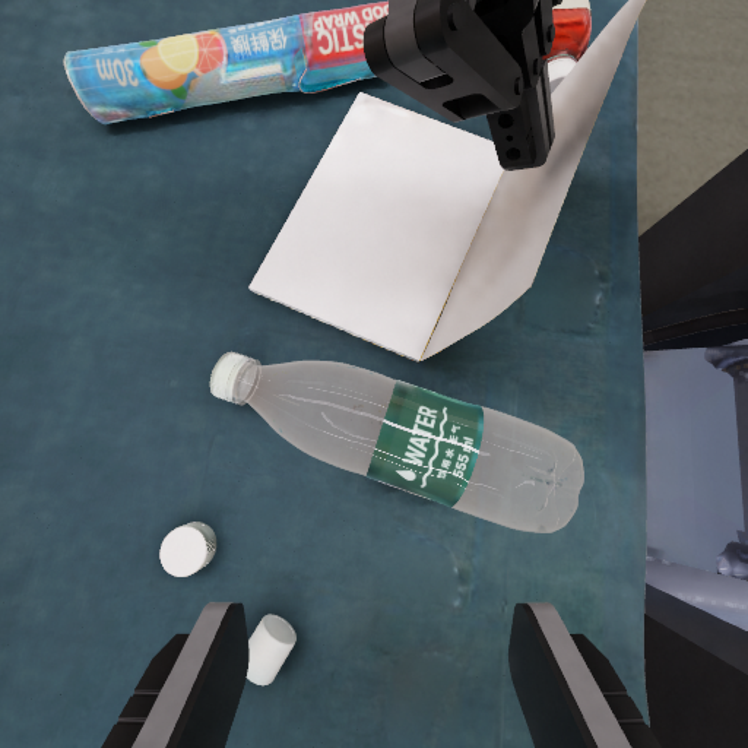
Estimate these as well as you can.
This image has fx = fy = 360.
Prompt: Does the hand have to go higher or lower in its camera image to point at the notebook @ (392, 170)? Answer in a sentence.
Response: Nudge it up.

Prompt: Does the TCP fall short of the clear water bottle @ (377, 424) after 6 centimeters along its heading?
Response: yep

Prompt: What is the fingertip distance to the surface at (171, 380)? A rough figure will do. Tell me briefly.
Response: 25 centimeters away.

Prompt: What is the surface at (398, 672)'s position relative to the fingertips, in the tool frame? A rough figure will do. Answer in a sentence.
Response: It's 1 centimeter to the right, 17 centimeters down and 11 centimeters forward.

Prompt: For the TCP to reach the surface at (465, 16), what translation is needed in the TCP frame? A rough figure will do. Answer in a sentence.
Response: Head 2 centimeters to the right, 14 centimeters up and 5 centimeters forward.

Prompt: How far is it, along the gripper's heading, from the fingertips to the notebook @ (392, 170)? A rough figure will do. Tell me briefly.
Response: 28 centimeters in the pointing direction.

